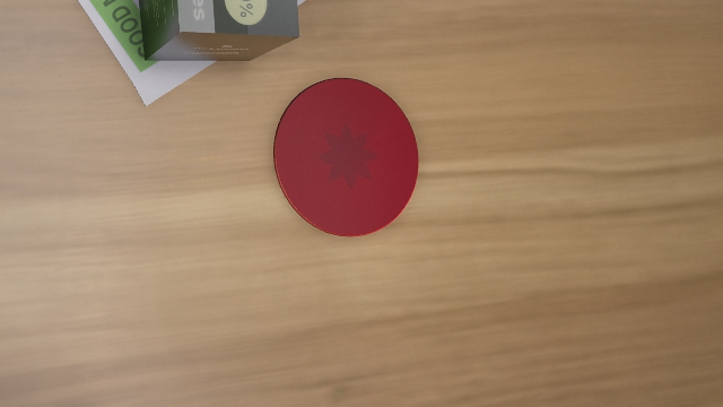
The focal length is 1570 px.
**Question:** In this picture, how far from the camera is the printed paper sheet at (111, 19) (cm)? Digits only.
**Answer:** 83.7

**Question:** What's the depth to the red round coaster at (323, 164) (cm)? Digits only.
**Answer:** 88.2

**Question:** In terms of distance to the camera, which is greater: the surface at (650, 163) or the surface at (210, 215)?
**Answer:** surface at (650, 163)

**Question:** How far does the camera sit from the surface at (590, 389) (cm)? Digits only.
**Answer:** 94.9

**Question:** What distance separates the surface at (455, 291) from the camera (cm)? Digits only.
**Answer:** 91.5

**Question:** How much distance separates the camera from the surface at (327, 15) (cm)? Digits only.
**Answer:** 89.6

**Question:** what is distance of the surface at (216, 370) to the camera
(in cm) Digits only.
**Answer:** 84.4

